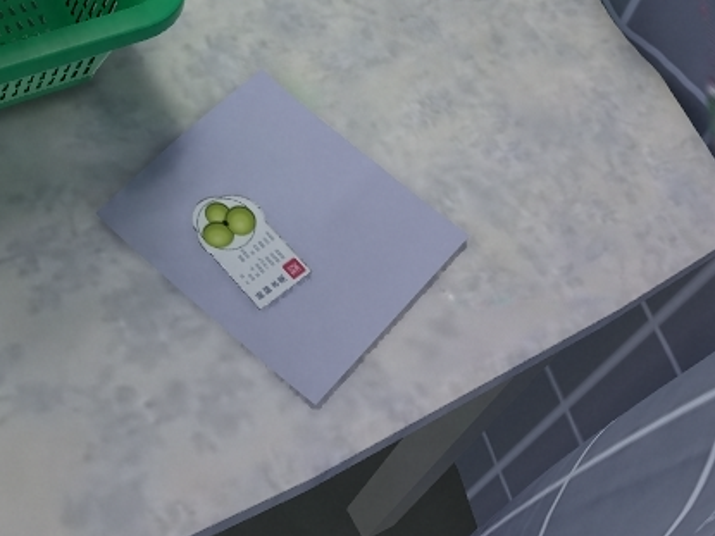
Measured side to side, is the lavender sheet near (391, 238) larger than 100 millimeters? (Y/N)
Answer: Y
If you measured the white sticker with a tape, what would you get along its longest side? In millimeters, please. Just the number.
Answer: 70
What is the depth value of the white sticker? In millimeters, please. Just the number.
Answer: 666
